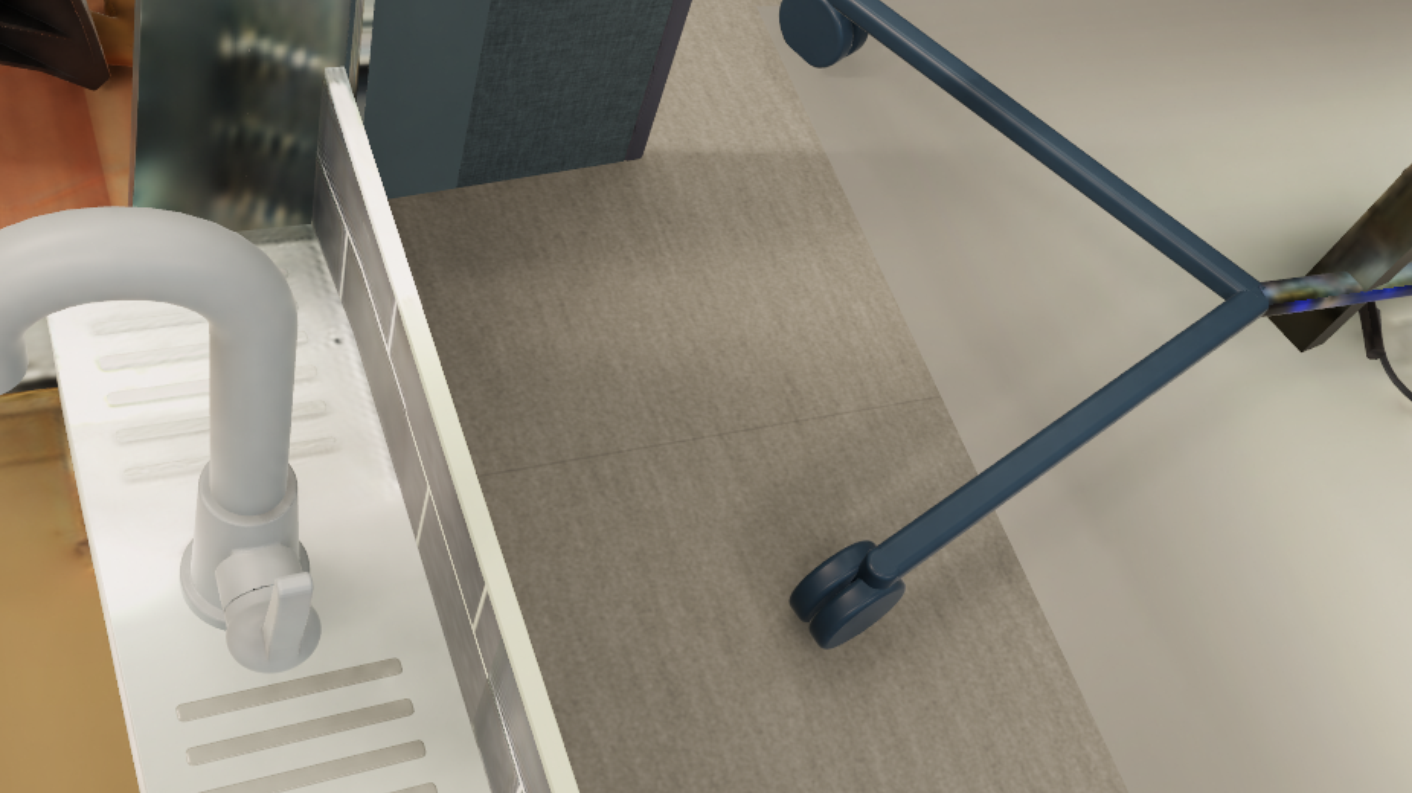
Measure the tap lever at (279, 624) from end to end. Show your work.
Physical size ≈ 3.3 cm
Edges: (225, 635), (318, 617)
Size in pixels = √((318 − 225)² + (635 − 617)²) = 95 px
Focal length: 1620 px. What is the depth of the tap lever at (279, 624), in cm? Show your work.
Depth = focal length × physical size / size in pixels = 1620 × 3.3 / 95 = 56.3 cm
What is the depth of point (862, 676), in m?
1.341
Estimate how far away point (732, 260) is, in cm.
153.4
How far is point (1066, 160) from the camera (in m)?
1.581
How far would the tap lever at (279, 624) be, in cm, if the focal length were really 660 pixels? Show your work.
Depth = focal length × physical size / size in pixels = 660 × 3.3 / 95 = 22.9 cm
